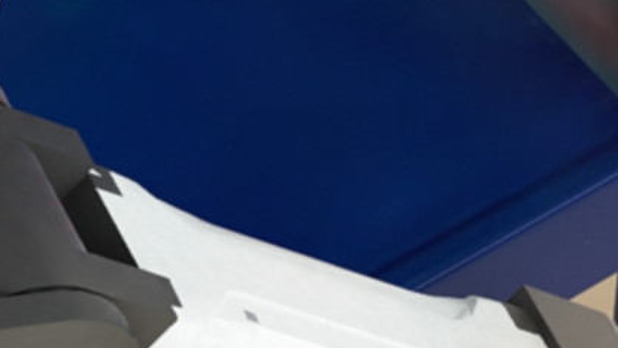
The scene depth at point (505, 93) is 7 feet.
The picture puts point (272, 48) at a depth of 7 feet.
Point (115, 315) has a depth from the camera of 5 feet.
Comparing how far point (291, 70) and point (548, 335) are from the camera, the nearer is point (548, 335).
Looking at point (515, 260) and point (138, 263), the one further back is point (515, 260).
